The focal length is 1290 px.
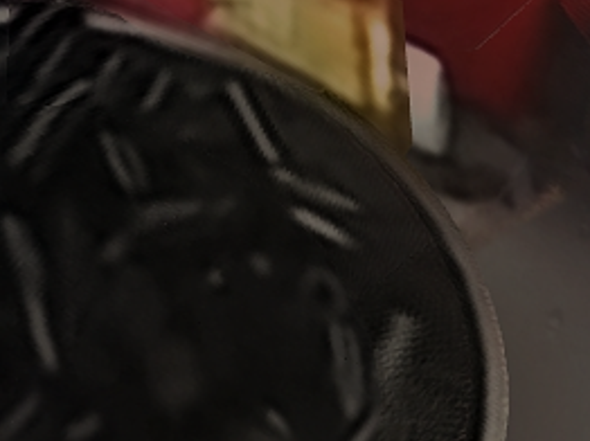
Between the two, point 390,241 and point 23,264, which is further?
point 390,241

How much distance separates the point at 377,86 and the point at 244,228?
62mm

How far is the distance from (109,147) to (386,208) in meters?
0.079

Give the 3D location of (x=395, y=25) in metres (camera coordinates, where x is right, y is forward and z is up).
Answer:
(0.031, 0.412, 0.061)

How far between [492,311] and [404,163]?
0.052 metres

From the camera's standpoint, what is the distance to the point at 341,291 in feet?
1.172

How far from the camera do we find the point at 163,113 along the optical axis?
0.373 meters

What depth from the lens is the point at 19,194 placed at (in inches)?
13.28

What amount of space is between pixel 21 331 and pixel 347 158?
10.7 cm

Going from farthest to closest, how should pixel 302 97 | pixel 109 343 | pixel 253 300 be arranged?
pixel 302 97 > pixel 253 300 > pixel 109 343

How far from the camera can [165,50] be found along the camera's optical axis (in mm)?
367

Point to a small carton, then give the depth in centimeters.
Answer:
[341, 25], 39.5 centimeters

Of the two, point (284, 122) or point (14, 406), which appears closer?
point (14, 406)

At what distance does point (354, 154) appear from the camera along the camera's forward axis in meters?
0.362

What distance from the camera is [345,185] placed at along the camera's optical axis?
0.363 metres

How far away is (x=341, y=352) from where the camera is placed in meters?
0.342

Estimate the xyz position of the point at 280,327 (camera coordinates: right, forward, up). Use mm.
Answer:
(-4, 339, -28)

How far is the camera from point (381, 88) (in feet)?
1.267
